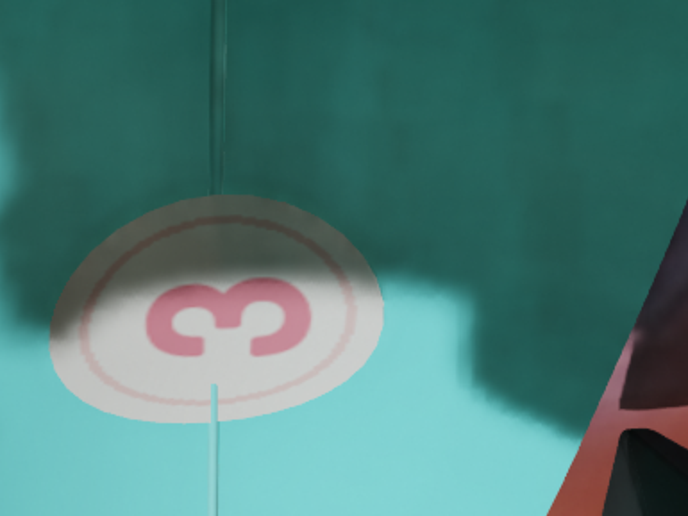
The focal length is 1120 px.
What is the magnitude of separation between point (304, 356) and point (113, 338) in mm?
20

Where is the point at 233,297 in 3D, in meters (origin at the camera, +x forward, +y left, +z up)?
(0.110, 0.011, -0.004)

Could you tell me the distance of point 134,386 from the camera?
115 millimetres

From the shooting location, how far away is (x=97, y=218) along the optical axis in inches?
3.90

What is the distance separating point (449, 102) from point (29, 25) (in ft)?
0.116

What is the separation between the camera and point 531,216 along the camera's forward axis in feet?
0.334

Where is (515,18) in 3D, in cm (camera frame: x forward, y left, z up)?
(8.9, -1.3, 1.9)

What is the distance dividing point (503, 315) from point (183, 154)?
1.38 inches

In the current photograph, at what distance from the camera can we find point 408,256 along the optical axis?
0.108 meters

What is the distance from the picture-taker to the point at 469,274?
0.108 meters

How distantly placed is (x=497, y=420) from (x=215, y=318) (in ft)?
0.104

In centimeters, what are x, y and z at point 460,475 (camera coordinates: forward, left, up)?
(12.7, -1.2, -2.4)

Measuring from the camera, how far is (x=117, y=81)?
9.0cm

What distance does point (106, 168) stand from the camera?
9.6 cm

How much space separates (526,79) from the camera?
0.093 metres

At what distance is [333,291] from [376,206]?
1.1cm

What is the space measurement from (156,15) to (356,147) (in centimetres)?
2.2

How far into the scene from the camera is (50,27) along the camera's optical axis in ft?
0.275
